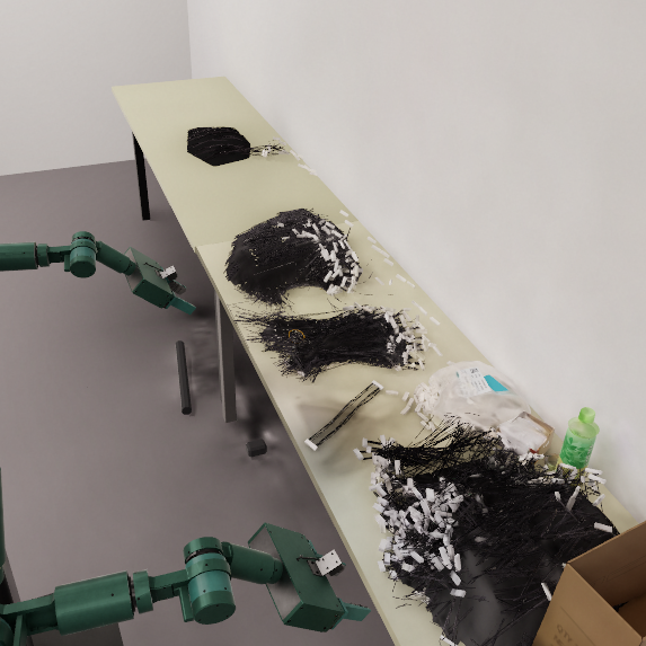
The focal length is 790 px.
how far away is the small open box at pixel x=543, y=430 from the camera in this shot
[m]
Answer:
1.9 m
how far away is point x=29, y=346 from the camera in this shot
[m]
Answer:
3.4 m
how far away is point x=328, y=459 from the camera in this shot
[m]
Answer:
1.8 m
how far away is point x=626, y=24 from the camera in this shot
[m]
Answer:
1.5 m
how far away is point x=377, y=247 from the camera in this shot
[m]
Answer:
2.6 m
how far away is point x=563, y=138 from the camera in this shot
[m]
Answer:
1.7 m
Work out which of point x=283, y=170 and point x=468, y=107 is closer to the camera.
Answer:
point x=468, y=107
I'd like to know the distance between the small open box at pixel x=543, y=430 and point x=468, y=107. [m]
Answer:
0.8 m
